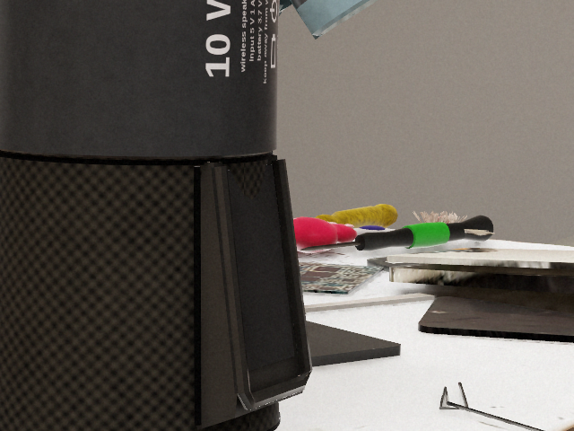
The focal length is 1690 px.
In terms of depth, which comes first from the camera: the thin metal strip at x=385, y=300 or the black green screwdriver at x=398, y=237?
The thin metal strip
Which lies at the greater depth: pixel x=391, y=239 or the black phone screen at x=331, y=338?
Pixel x=391, y=239
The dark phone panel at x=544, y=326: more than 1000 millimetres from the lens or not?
Nope
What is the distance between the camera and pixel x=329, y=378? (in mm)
626 millimetres
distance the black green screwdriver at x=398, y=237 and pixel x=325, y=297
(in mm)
172 millimetres
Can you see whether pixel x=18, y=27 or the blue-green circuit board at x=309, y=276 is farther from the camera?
The blue-green circuit board at x=309, y=276
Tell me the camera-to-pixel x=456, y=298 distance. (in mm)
794 millimetres
